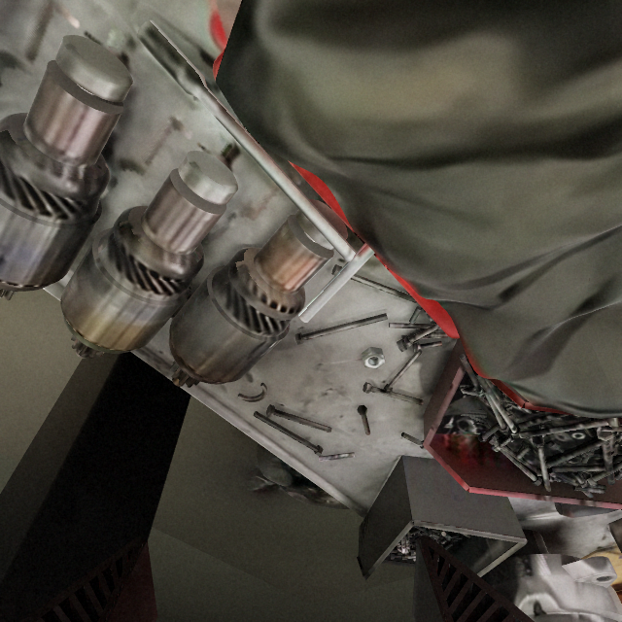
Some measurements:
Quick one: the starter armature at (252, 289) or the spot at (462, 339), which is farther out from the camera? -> The starter armature at (252, 289).
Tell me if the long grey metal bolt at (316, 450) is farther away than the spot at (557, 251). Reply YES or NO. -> YES.
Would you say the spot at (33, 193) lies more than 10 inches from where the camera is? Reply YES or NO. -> NO.
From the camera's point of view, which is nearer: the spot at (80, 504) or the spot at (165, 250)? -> The spot at (165, 250).
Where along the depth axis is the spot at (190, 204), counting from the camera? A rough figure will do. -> 8 inches.
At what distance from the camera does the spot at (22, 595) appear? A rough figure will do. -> 17 inches.
